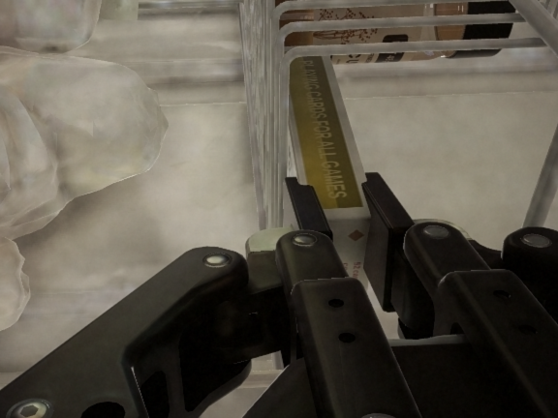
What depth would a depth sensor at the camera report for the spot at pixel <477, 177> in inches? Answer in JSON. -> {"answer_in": 11.9}
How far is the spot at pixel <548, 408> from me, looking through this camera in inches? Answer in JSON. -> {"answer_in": 3.1}
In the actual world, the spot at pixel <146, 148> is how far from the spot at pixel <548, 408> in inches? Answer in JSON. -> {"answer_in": 8.3}
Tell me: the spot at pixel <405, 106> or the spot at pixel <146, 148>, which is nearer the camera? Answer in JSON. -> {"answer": "spot at pixel <146, 148>"}
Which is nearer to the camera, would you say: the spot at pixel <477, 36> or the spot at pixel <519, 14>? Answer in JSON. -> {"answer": "spot at pixel <519, 14>"}
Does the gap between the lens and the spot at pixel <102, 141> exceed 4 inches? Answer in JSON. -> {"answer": true}
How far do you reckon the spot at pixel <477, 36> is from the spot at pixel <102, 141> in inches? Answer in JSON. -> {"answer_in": 6.3}
